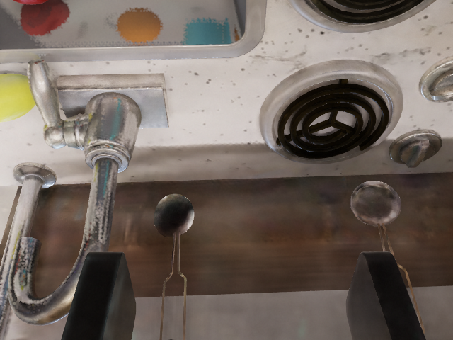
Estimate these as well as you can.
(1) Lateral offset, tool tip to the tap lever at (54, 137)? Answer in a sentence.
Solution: The side-to-side move that centers the gripper on the tap lever at (54, 137) is 14cm left.
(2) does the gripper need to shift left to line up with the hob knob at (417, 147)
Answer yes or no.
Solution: no
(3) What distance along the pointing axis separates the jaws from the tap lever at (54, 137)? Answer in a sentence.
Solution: The fingertips would draw even with the tap lever at (54, 137) after a forward move of 24cm.
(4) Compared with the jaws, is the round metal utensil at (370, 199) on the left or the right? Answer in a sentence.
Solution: For alignment with the round metal utensil at (370, 199), the direction of travel is right.
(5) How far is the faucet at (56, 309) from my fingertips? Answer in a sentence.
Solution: The faucet at (56, 309) is located 25cm from the end effector's fingertips.
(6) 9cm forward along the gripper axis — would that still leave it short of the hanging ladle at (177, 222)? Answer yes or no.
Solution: yes
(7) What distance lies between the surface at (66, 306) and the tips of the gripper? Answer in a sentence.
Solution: The separation between the fingertips and the surface at (66, 306) measures 24cm.
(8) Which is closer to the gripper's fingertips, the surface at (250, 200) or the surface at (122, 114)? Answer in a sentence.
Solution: Of the surface at (250, 200) and the surface at (122, 114), the one with less distance to the fingertips is the surface at (122, 114).
